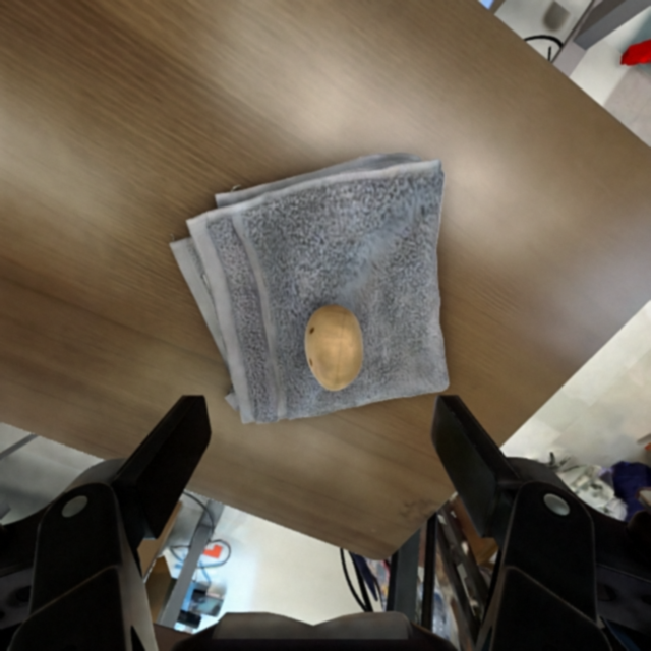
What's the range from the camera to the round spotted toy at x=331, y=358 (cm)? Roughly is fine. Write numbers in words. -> Fourteen centimetres
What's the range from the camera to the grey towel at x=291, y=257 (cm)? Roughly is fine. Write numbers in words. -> Seventeen centimetres
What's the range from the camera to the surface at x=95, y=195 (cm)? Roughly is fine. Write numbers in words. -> Eighteen centimetres
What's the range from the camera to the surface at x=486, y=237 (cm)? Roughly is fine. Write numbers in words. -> Nineteen centimetres
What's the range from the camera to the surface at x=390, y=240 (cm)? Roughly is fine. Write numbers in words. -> Seventeen centimetres
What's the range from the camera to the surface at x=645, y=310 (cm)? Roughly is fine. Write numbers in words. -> Ninety-three centimetres
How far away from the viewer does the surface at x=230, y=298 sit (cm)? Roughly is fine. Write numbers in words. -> Nineteen centimetres
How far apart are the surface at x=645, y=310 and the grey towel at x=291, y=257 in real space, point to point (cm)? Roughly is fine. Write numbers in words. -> One hundred thirty-eight centimetres
